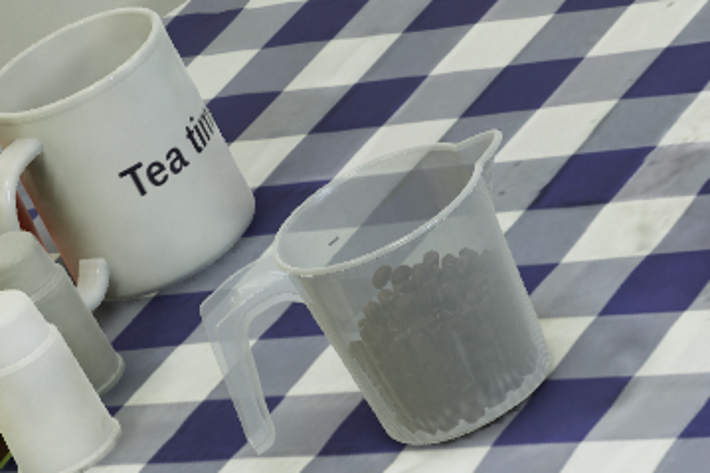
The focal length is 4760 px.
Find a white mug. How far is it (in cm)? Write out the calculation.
Location: (111, 107)
Edge pixels: (35, 41), (166, 288)
Span in the image = √((166 - 35)² + (288 - 41)²) = 280 px
Real span ≈ 12.4 cm
Distance from the camera = focal length × real span / span in the image = 4760 × 12.4 / 280 = 210.8 cm
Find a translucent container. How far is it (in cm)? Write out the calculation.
Location: (402, 272)
Edge pixels: (340, 176), (399, 440)
Span in the image = √((399 - 340)² + (440 - 176)²) = 271 px
Real span ≈ 10.3 cm
Distance from the camera = focal length × real span / span in the image = 4760 × 10.3 / 271 = 180.9 cm
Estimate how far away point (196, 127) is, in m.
1.97
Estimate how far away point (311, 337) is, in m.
1.89
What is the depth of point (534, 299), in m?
1.83
